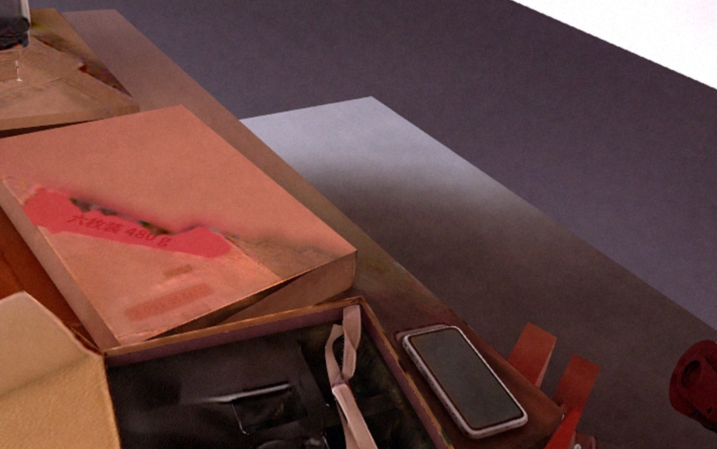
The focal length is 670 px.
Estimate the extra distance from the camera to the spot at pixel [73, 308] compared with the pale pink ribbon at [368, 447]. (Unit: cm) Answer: By about 20.0 centimetres.
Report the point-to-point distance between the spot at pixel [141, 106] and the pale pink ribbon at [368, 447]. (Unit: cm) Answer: The distance is about 86.5 centimetres.
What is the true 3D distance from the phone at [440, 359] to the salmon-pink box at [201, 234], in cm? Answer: Best guess: 32.6 centimetres.
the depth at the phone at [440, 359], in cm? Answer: Close to 76.5 centimetres.
